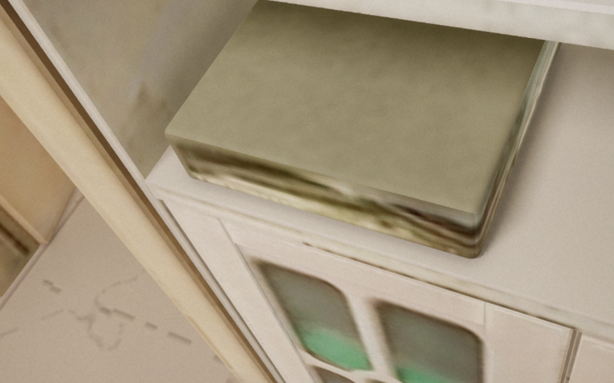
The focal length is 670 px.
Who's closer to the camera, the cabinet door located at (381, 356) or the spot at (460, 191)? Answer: The spot at (460, 191).
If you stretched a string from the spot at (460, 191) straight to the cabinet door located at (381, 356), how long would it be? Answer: 34 centimeters.
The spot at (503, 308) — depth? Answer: 51 centimeters.
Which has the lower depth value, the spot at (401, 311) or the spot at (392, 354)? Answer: The spot at (401, 311).
